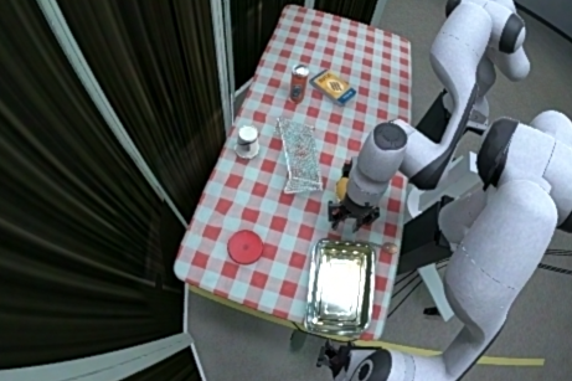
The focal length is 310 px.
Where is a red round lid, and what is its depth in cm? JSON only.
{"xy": [245, 250], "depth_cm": 79.5}
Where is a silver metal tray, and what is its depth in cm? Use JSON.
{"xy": [353, 297], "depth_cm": 73.7}
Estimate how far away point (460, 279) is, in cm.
28.7
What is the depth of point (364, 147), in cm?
57.0
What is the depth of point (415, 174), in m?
0.571
